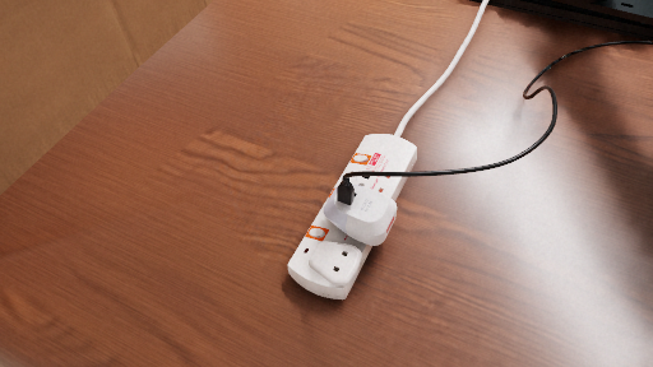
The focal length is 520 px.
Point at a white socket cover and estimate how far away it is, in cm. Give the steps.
Pixel: (336, 260)
Endpoints: (315, 250), (356, 271)
Apparent size = sqrt((356 - 315)**2 + (271 - 250)**2) = 46 px
True size ~ 4.6 cm
Distance from the camera = focal length * true size / apparent size = 520 * 4.6 / 46 = 52.0 cm
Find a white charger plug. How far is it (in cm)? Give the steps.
Pixel: (371, 227)
Endpoints: (330, 197), (391, 227)
Apparent size = sqrt((391 - 330)**2 + (227 - 197)**2) = 68 px
True size ~ 6.8 cm
Distance from the camera = focal length * true size / apparent size = 520 * 6.8 / 68 = 52.0 cm
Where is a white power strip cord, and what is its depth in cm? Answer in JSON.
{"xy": [453, 65], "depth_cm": 70.4}
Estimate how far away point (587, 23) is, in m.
0.741
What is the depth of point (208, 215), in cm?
59.3
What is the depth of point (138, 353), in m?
0.501
